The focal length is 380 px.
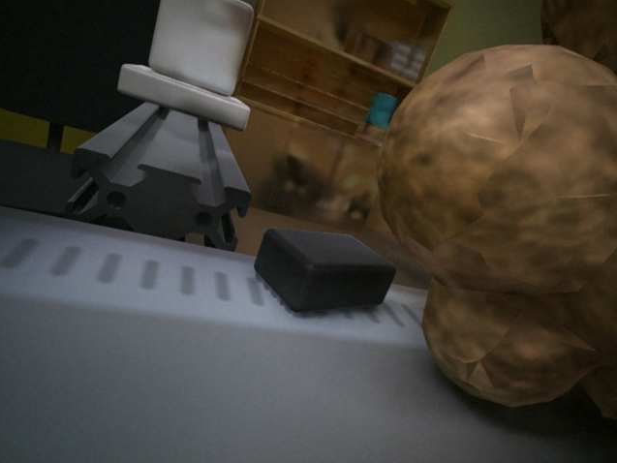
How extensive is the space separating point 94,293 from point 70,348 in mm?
21

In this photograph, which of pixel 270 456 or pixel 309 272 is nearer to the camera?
pixel 270 456

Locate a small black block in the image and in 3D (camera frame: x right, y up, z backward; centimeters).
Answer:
[329, 270], at (0.7, -1.2, -11.8)

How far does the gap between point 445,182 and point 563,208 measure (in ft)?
0.068

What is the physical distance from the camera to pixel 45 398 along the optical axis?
6.5 centimetres

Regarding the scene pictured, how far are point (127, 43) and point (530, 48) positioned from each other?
48.31 inches

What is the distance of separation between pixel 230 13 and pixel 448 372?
0.997 feet

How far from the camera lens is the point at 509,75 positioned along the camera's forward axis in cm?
7.2

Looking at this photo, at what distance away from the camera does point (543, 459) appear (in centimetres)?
9.5

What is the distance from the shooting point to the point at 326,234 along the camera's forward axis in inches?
5.80

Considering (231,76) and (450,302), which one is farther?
(231,76)

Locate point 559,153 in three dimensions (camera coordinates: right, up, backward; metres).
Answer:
(0.044, 0.014, -0.066)

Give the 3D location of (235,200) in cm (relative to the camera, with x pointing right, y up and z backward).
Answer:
(-2.8, 1.2, -14.3)

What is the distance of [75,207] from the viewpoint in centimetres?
13.2

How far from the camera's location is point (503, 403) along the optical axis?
0.097 m

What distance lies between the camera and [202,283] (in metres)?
0.119

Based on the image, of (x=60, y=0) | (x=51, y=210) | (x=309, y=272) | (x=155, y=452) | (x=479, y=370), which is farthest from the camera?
(x=60, y=0)

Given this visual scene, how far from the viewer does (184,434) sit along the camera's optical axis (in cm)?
6.8
